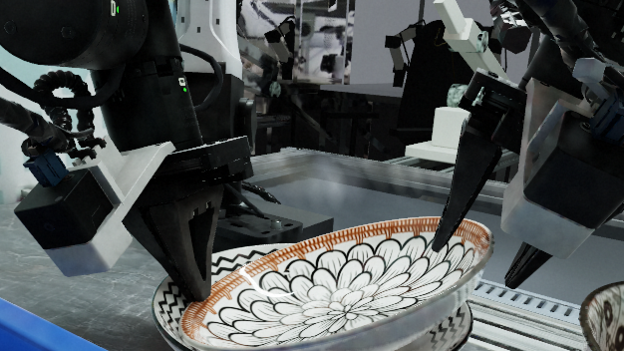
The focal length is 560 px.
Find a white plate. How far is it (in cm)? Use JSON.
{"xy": [390, 308], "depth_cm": 35.5}
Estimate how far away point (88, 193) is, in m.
0.27
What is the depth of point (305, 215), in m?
0.63
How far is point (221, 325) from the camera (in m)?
0.38
